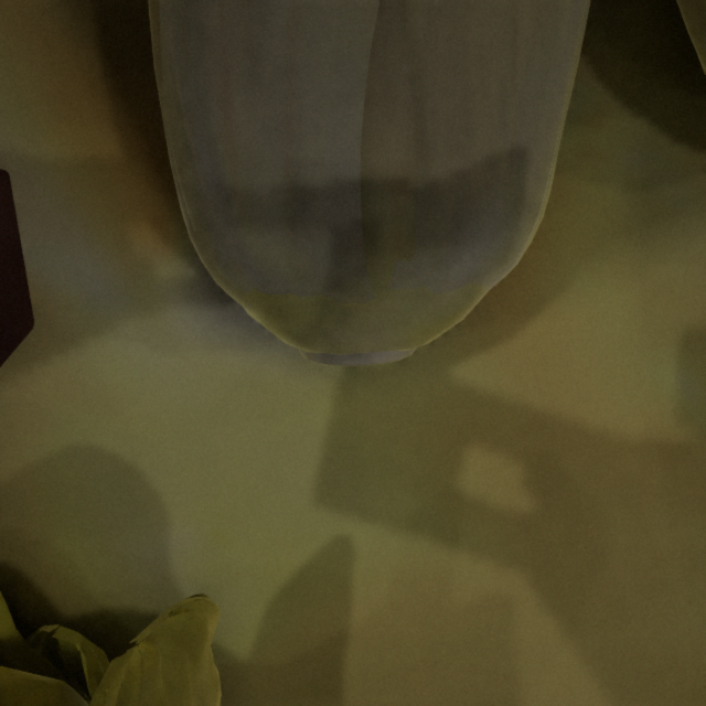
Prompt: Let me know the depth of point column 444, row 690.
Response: 210 mm from the camera.

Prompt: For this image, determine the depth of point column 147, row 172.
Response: Maybe 195 mm.

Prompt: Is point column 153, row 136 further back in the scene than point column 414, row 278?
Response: yes

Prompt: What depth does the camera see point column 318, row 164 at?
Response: Roughly 127 mm from the viewpoint.

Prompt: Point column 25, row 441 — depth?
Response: About 196 mm from the camera.

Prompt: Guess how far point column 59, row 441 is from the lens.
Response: The depth is 197 mm.

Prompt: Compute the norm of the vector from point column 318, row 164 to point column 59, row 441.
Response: Just about 107 mm.

